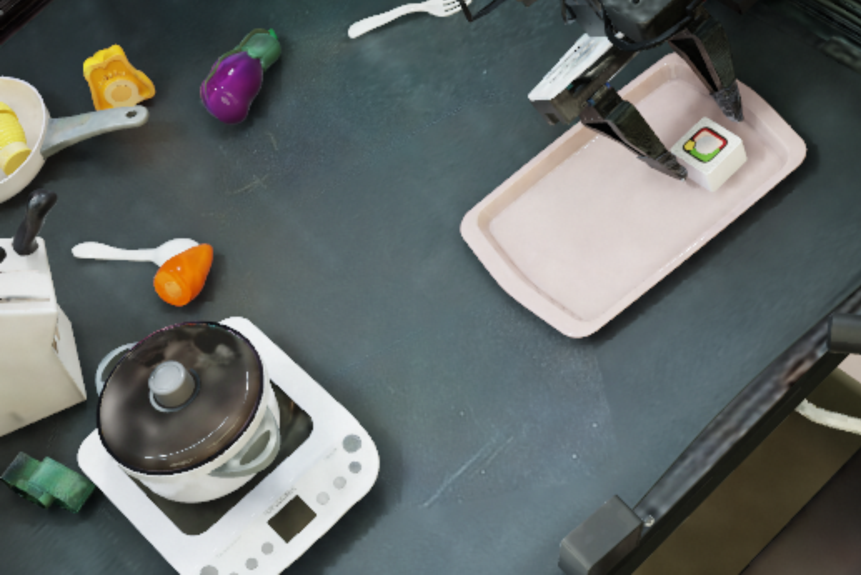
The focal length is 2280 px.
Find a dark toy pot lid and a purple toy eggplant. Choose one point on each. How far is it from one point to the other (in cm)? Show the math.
Dark toy pot lid: pixel (189, 370), depth ≈ 149.1 cm
Purple toy eggplant: pixel (232, 89), depth ≈ 172.4 cm
Difference in the image plane ≈ 20.0 cm
Depth difference = 172.4 - 149.1 = 23.3 cm
Straight-line distance = √(difference in the image plane² + depth difference²) = √(20.0² + 23.3²) = 30.7 cm
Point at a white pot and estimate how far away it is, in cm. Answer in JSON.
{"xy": [242, 462], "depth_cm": 146.4}
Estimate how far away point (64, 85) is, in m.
1.82
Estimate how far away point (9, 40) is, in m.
1.87
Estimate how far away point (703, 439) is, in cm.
148.0
